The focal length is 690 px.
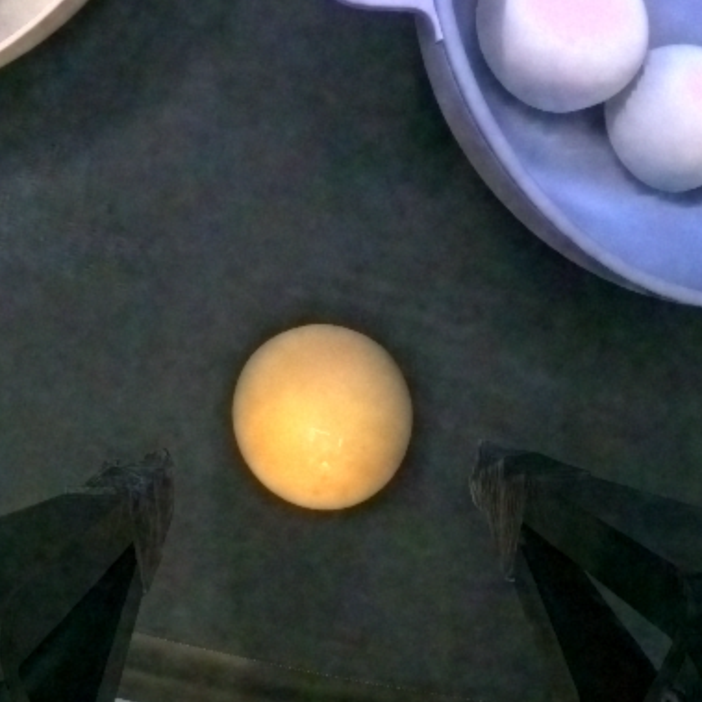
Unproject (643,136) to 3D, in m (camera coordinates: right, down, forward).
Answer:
(0.067, -0.048, 0.142)

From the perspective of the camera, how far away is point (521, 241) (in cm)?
16.5

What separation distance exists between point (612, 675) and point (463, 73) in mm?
102

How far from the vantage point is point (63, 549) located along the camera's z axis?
85 millimetres

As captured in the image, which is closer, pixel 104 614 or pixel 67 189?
pixel 104 614

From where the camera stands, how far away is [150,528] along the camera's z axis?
12.2 cm

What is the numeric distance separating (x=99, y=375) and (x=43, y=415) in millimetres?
19

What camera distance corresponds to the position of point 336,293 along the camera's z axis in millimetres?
163

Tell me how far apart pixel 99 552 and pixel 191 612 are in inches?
3.47

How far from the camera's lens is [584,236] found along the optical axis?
111 millimetres

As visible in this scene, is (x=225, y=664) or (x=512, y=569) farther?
(x=225, y=664)

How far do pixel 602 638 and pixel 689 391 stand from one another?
9.5 centimetres

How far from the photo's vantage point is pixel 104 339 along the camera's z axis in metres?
0.16

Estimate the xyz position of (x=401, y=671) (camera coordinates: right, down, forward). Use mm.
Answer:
(16, 94, 187)

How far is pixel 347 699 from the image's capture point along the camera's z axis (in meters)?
0.19

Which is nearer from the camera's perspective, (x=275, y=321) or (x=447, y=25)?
(x=447, y=25)

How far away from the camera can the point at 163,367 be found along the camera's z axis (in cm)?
16.2
